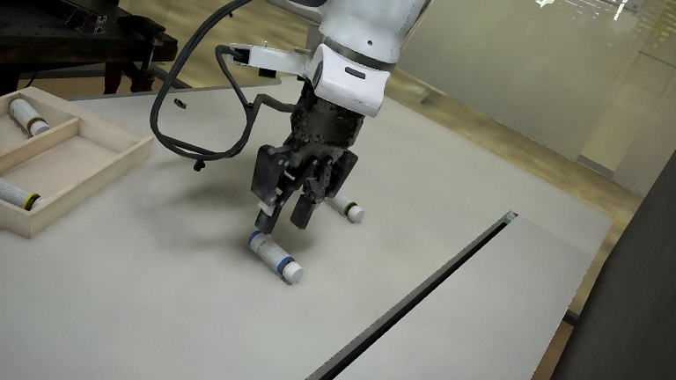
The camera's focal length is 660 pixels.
Could you estimate how far the white bottle at [265, 248] is from the camera?
[a] 30.3 in [b] 213.3 in [c] 58.1 in [d] 111.3 in
[a]
camera to the surface at [55, 263] longer than camera to the surface at [54, 122]?
[a] No [b] Yes
[a]
Can you tell how far the surface at [55, 286] is from the camera?
[a] 34.2 in [b] 49.1 in [c] 23.9 in
[c]
